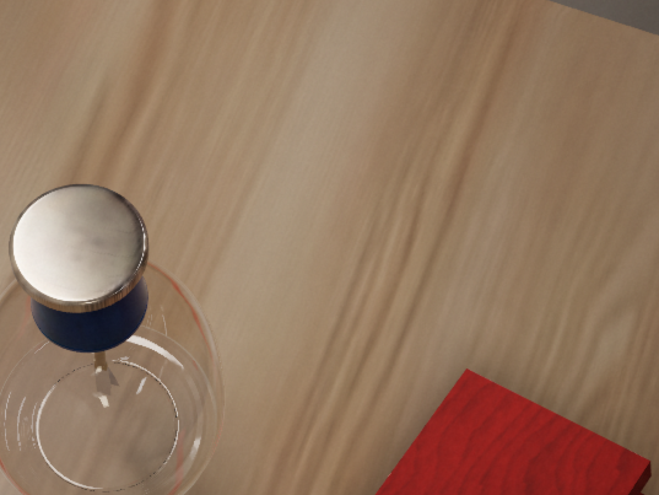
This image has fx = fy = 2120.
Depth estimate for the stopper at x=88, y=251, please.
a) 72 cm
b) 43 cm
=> a
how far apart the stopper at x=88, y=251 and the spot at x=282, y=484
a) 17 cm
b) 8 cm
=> a
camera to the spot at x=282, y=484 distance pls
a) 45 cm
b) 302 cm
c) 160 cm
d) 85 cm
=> d
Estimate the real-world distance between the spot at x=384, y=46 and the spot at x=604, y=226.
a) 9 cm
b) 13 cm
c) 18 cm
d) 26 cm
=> b
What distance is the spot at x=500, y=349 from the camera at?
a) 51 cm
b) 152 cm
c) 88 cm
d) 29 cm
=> c
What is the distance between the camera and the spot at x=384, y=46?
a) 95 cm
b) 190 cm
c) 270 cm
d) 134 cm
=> a
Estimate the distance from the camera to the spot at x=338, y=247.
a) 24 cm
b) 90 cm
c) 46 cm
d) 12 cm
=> b
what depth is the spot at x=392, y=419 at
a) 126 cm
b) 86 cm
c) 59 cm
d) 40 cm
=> b
